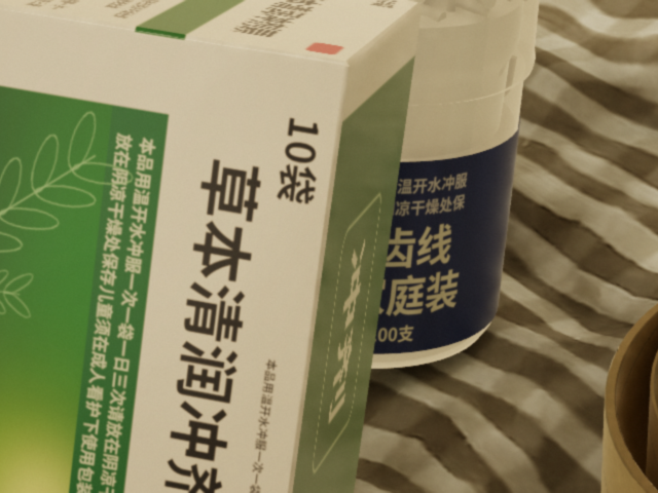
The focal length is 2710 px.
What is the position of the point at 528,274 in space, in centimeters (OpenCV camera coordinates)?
(4.3, 0.6, 58.6)

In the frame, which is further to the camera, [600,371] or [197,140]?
[600,371]

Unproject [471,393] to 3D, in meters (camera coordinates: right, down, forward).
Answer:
(0.028, 0.029, 0.531)

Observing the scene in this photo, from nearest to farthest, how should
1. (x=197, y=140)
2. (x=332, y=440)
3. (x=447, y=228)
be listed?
(x=197, y=140) < (x=332, y=440) < (x=447, y=228)

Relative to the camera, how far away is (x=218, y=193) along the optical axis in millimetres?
398

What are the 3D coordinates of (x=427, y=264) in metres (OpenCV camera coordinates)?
(0.019, 0.003, 0.523)

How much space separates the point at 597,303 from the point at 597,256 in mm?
14

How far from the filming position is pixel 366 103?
1.350 feet

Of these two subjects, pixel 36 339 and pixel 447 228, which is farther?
pixel 447 228

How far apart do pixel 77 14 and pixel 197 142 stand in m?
0.026

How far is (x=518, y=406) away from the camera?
53.0 cm

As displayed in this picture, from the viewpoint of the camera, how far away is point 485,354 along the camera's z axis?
548mm

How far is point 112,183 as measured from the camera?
15.77 inches

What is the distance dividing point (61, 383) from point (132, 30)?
5.5 cm

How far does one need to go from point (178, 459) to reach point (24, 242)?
40 mm

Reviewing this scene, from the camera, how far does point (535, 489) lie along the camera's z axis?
0.516 metres

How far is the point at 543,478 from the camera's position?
0.518m

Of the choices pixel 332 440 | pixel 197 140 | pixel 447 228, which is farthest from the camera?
pixel 447 228

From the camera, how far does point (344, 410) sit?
44.5 cm

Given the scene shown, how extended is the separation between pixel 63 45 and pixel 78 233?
0.093 feet

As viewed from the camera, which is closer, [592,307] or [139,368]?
[139,368]

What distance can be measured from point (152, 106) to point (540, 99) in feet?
0.787

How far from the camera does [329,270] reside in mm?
404
